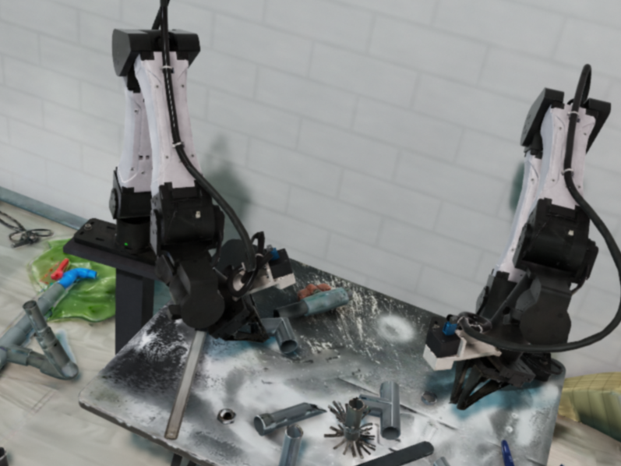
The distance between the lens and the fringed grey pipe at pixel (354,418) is 37.7 in.
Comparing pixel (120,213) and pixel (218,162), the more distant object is pixel (218,162).
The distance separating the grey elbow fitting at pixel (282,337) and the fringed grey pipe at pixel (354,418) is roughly 7.1 in.
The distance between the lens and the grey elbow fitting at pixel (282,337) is 42.5 in.
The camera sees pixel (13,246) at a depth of 66.9 in.
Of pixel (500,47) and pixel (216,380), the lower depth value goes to pixel (216,380).
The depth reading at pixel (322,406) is 41.2 in.
